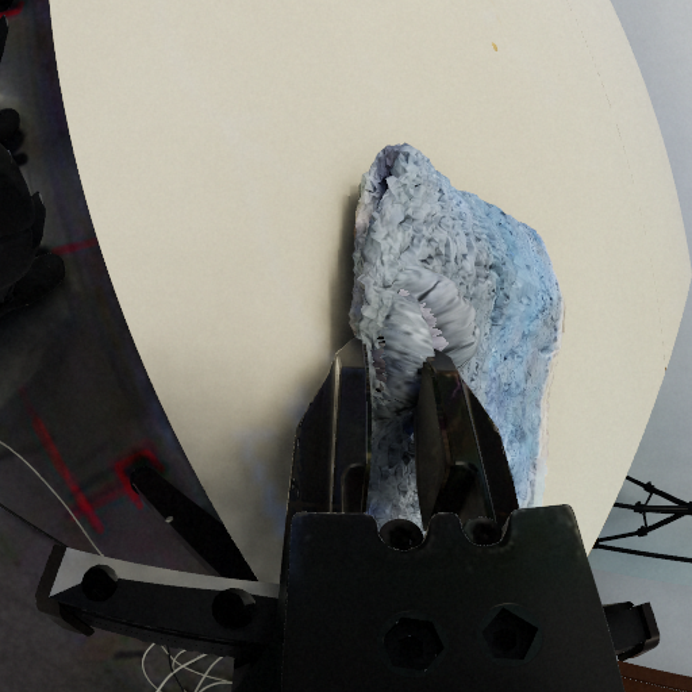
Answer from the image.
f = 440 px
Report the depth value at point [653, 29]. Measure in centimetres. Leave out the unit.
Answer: 89.0
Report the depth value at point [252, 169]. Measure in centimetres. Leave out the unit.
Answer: 13.0
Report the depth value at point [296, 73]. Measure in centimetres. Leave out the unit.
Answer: 14.1
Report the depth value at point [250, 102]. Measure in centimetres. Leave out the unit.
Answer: 12.9
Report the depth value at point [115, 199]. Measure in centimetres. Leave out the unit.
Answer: 10.3
